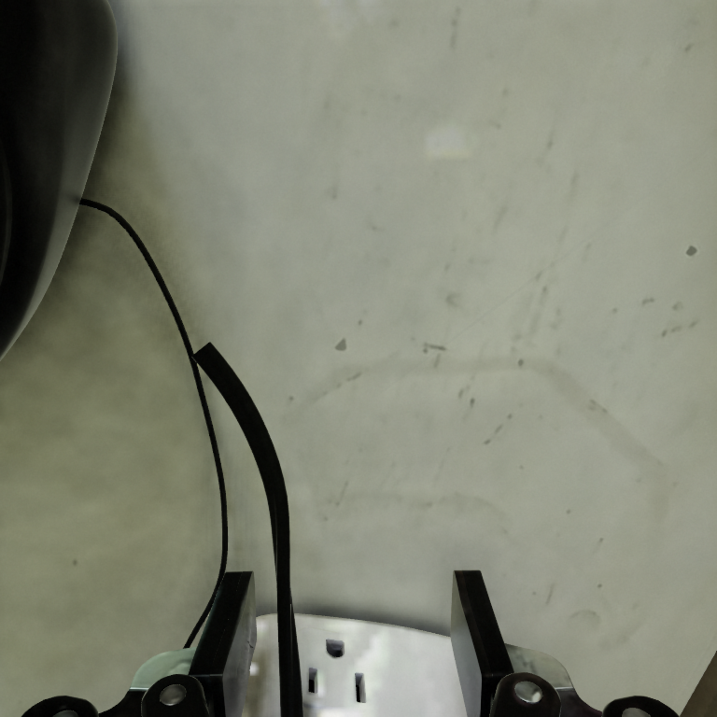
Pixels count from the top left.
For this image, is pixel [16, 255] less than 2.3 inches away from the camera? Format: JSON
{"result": false}
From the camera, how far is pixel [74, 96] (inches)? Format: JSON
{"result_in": 4.5}
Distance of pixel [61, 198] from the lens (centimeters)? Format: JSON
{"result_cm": 11.9}
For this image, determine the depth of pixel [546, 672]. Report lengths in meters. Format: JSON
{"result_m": 0.132}
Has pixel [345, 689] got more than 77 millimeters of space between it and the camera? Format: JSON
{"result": true}
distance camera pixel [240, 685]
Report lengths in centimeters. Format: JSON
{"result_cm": 14.1}
